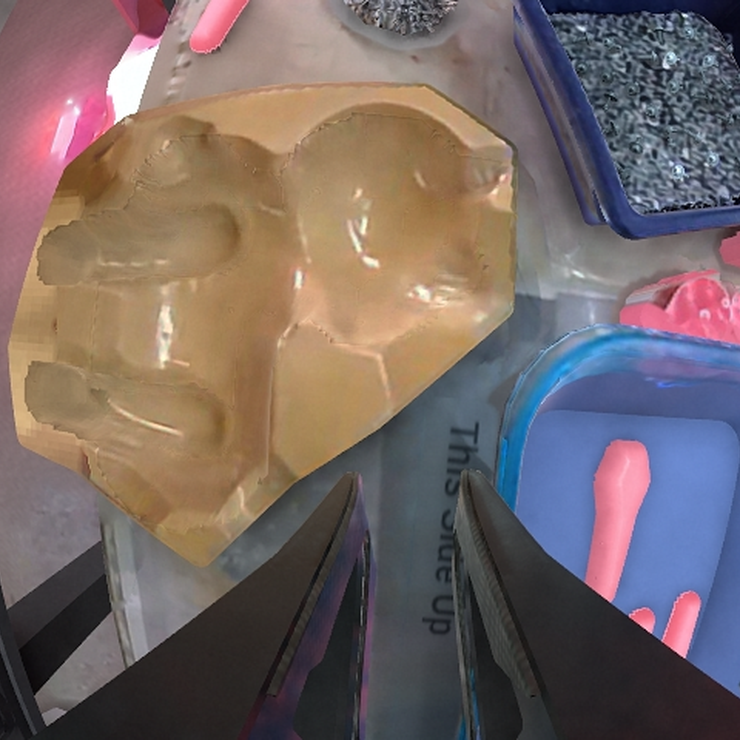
So if I just push forward from here, do I pass within 2 centimetres of the tan tray at (278,329)?
Answer:
No.
what's the side-to-side gap from the fingers to the spot at pixel (159,464)
Round it.
Answer:
10 centimetres left.
Is the spot at pixel (104,313) less than 8.3 centimetres from where the fingers end?
Answer:
No.
What is the remaining forward travel for the fingers to reach the tan tray at (278,329)? Round it.
Answer:
Approximately 7 centimetres.
Compute the distance along the gripper's forward axis from the finger tips to the spot at pixel (159,464). Round it.
Answer:
Approximately 5 centimetres.
